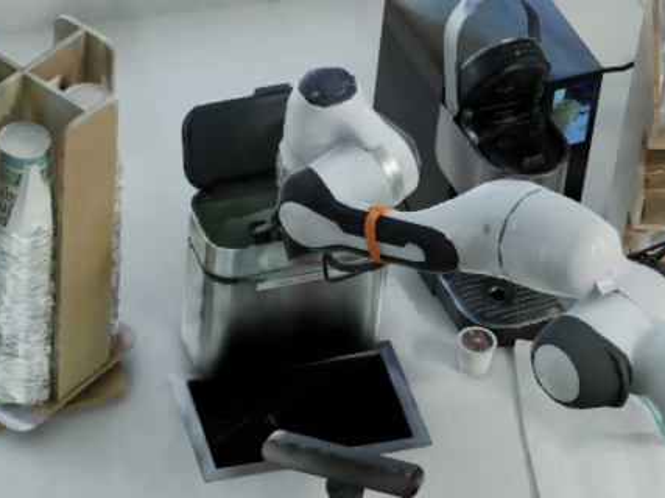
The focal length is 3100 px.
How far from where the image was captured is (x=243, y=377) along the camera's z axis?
3.870 metres

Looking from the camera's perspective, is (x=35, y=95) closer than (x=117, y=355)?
Yes

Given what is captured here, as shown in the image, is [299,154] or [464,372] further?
[464,372]

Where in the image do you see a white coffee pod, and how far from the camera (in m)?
(477, 358), 3.866 m

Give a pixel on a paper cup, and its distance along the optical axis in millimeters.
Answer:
(19, 147), 3504 millimeters

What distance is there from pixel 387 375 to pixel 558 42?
1.536 ft

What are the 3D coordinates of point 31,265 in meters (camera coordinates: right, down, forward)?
(-0.347, 0.019, 3.585)

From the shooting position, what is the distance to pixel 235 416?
12.938 feet

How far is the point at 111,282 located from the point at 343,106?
0.377 meters

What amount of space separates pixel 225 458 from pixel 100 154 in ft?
1.933

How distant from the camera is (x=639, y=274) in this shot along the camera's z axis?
338.4 cm

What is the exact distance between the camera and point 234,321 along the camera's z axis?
3.781 metres

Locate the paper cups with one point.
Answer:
(10, 268)

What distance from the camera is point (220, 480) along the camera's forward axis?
3.728 m

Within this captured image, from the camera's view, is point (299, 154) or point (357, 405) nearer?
point (299, 154)

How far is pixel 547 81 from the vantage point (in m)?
3.812

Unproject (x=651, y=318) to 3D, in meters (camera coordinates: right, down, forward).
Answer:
(0.344, 0.075, 3.349)

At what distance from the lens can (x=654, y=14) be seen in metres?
3.838

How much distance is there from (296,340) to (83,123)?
0.496 meters

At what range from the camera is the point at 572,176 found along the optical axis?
3.946m
